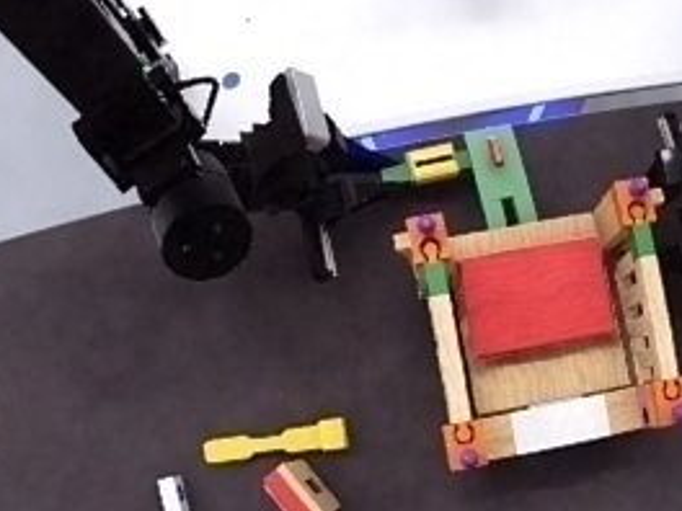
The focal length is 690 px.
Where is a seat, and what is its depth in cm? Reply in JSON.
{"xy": [548, 277], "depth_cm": 48.0}
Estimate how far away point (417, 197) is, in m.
0.585
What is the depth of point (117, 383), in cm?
59.9
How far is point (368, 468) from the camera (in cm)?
55.8
